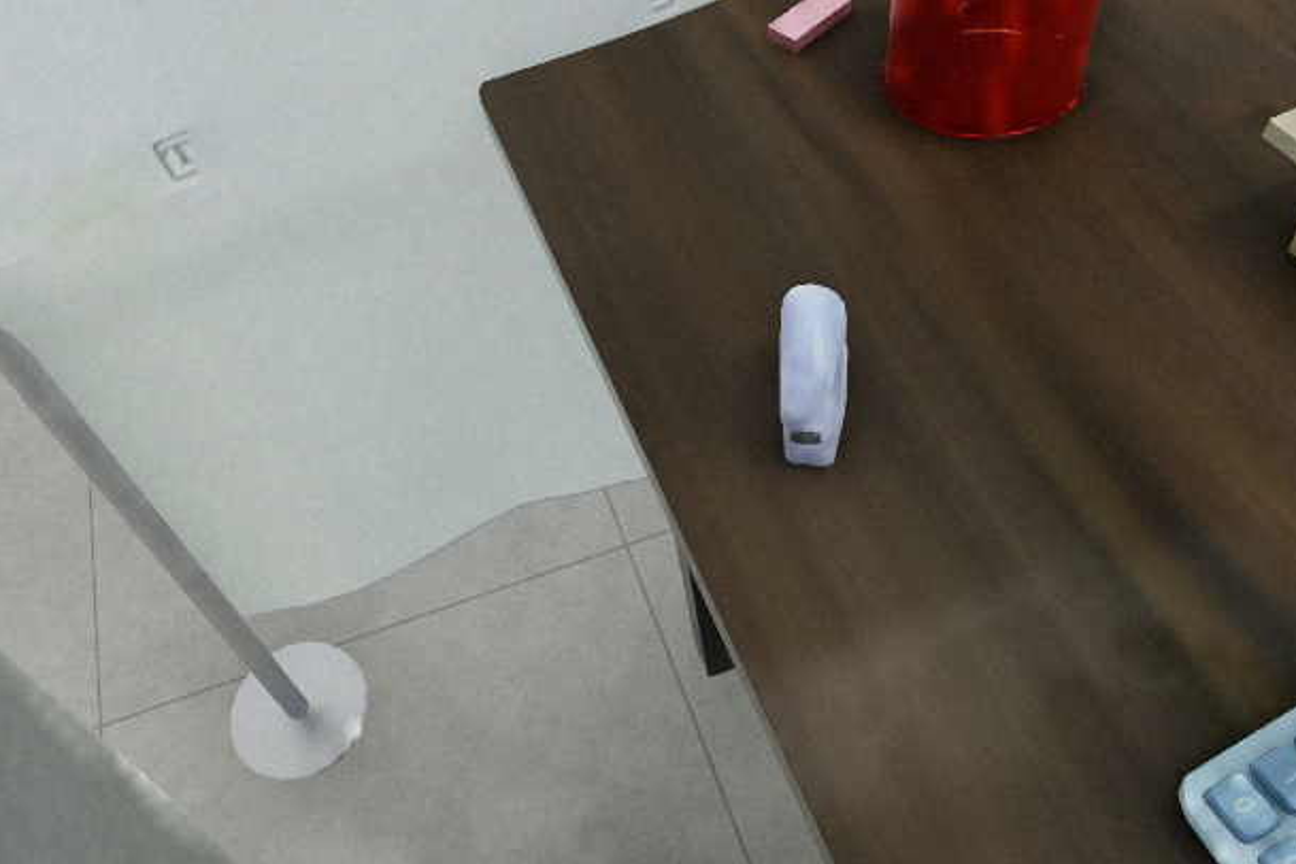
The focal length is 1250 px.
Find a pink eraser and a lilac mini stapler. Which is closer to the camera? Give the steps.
Pink eraser: at (811, 20), depth ≈ 68.8 cm
Lilac mini stapler: at (822, 316), depth ≈ 51.9 cm
Compare the depths: 51.9 < 68.8
Closer: lilac mini stapler
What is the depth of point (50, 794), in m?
0.232
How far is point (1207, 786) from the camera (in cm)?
40.6
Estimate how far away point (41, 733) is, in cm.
23.7
